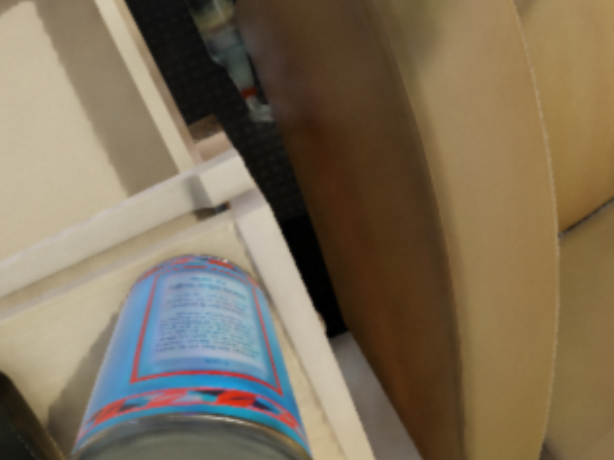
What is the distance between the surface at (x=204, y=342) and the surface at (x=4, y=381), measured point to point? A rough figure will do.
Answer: 15 cm
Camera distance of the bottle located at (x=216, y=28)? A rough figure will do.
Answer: 75 cm
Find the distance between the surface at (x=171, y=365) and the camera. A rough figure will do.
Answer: 11 cm
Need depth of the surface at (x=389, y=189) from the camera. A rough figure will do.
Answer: 33 cm
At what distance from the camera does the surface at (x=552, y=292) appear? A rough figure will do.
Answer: 31 cm
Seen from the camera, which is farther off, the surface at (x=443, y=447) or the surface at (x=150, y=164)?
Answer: The surface at (x=443, y=447)
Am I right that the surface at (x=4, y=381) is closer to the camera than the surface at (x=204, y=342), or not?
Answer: No
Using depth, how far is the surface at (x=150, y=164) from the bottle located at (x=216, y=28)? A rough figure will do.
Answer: 51 cm
